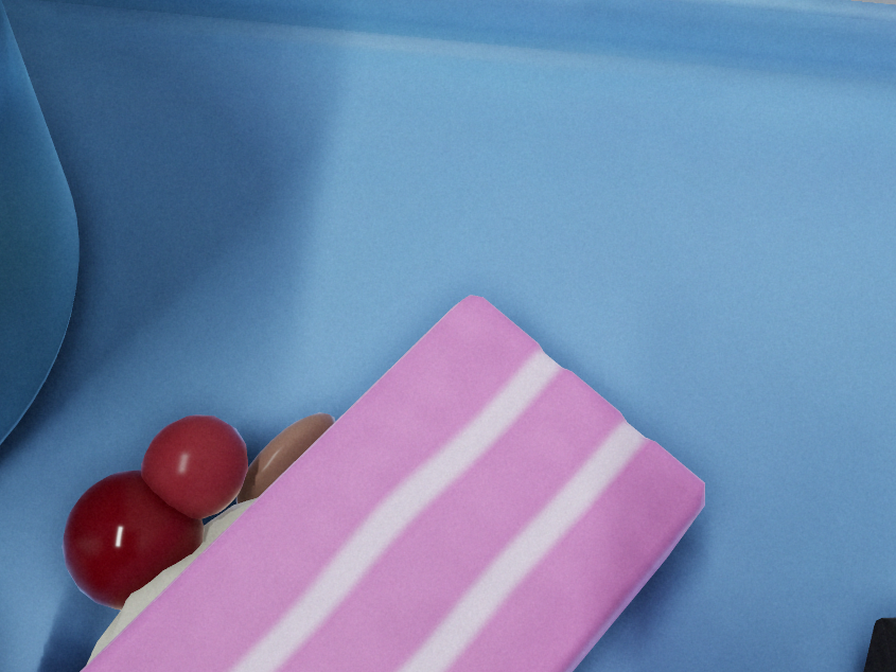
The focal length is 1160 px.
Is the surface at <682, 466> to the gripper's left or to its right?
right

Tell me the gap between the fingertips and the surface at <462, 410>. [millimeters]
about 23 mm

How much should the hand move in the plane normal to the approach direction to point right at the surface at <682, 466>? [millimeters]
right 23 mm, then up 18 mm

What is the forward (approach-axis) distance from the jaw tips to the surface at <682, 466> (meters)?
about 0.005 m

